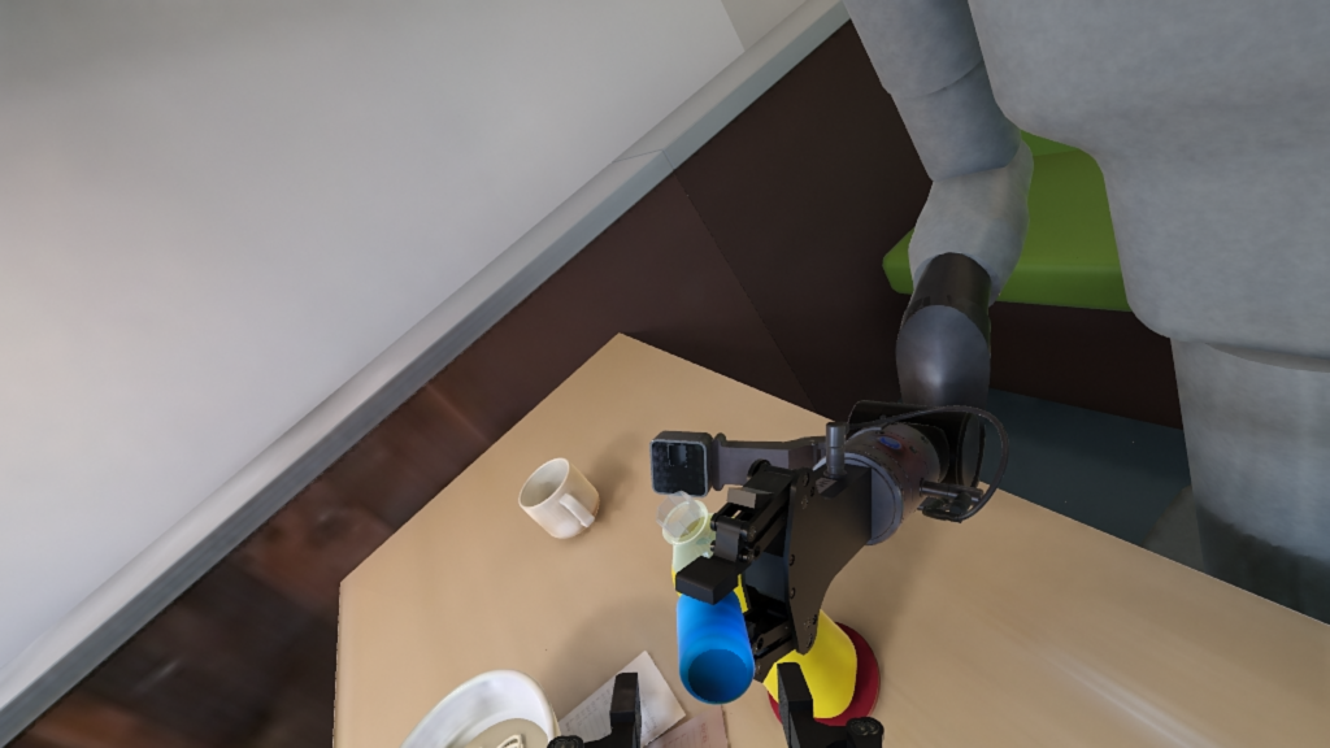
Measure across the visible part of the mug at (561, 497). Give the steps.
True size ≈ 8.3 cm
Opposite edges: (537, 522), (583, 476)
Size in pixels = √((583 - 537)² + (522 - 476)²) = 65 px
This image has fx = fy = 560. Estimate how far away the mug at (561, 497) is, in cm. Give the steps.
Depth = focal length · true size / size in pixels = 560 · 8.3 / 65 = 71.5 cm
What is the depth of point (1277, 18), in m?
0.21
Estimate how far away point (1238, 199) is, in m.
0.27
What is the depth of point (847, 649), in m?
0.42
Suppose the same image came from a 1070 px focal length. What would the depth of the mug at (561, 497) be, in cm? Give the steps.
Depth = focal length · true size / size in pixels = 1070 · 8.3 / 65 = 136.6 cm
